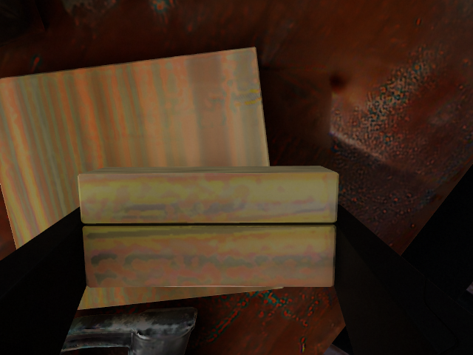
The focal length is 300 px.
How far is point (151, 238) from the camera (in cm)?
8.7
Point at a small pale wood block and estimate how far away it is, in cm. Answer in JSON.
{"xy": [120, 215], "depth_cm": 8.6}
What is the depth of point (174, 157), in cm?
14.9
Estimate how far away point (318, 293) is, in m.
0.180
